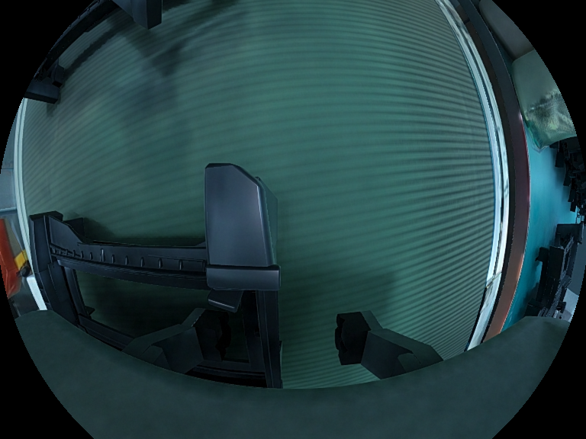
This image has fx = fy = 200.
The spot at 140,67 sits 8 centimeters from the camera.
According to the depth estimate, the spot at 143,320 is 12 centimeters from the camera.
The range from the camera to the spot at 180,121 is 10 centimeters.
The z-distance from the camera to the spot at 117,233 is 10 centimeters.
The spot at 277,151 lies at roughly 11 centimeters from the camera.
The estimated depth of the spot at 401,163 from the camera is 11 centimeters.
